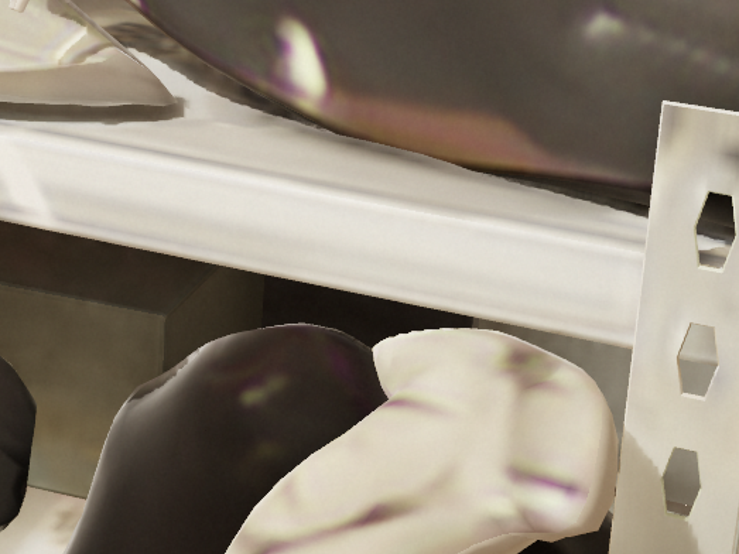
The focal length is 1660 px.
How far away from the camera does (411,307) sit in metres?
0.75

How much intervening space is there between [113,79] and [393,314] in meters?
0.33

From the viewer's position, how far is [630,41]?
0.41 meters

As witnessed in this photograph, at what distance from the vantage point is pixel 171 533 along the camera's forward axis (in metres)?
0.45

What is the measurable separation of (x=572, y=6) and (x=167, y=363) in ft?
0.95

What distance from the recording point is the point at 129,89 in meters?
0.45

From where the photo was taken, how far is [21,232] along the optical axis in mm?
712

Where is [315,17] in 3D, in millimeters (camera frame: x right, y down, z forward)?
(-15, -71, 453)

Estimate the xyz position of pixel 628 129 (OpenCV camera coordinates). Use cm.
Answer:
(6.3, -3.6, 40.7)

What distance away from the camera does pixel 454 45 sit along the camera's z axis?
0.44 metres

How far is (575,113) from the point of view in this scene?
41.6 centimetres

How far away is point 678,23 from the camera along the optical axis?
0.40 meters

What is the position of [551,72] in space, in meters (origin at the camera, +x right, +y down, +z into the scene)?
(0.046, -0.052, 0.421)

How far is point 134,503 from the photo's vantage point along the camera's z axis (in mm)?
467
